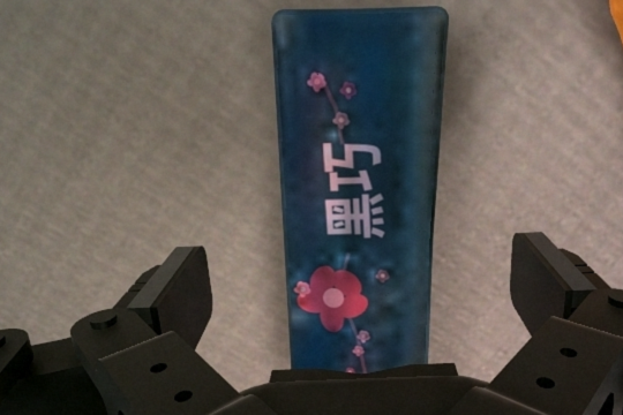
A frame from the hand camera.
Distance the end effector must still advance to come level with the dark blue box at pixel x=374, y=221? I need it in cm. Tell me briefly.
Answer: 3.3 centimeters more.
Could you work out how far sideways the hand has to go to line up with the dark blue box? I need it in cm. Reply in plain English.
Answer: 0.6 centimeters right to line up with the dark blue box.
In the end effector frame, what up/down move lines me up with the spot at pixel x=345, y=28? I need it in cm. Tell me briefly.
Answer: Should be 6.5 centimeters up.
How much more must the gripper move forward for its fingers to be level with the spot at pixel x=345, y=28? I need it in cm. Answer in a sentence.
Answer: It's 3.3 centimeters.
